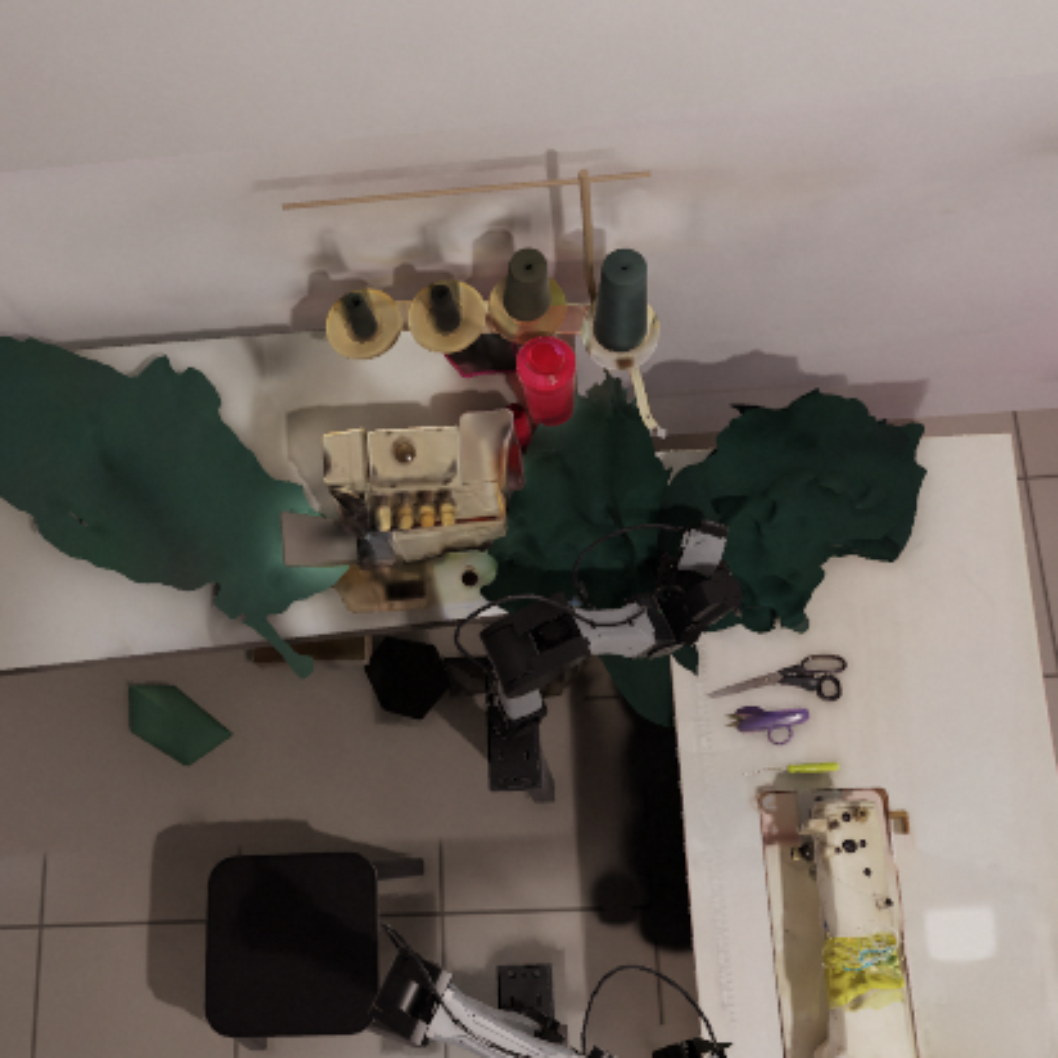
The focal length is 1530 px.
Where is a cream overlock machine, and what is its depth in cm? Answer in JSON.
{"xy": [440, 486], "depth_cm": 230.5}
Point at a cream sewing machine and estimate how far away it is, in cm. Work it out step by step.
Position in the image: (833, 905)
Endpoints: (776, 986), (911, 976)
Size in pixels = sqrt((911 - 776)**2 + (986 - 976)**2) = 135 px
Physical size ~ 18.8 cm
Distance = focal length * physical size / size in pixels = 1530 * 18.8 / 135 = 213.1 cm
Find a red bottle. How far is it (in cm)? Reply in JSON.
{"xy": [555, 407], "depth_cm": 241.1}
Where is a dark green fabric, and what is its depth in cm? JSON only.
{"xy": [823, 419], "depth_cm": 239.7}
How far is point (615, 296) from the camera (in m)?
2.240
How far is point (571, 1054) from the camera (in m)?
1.845
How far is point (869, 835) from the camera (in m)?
2.016
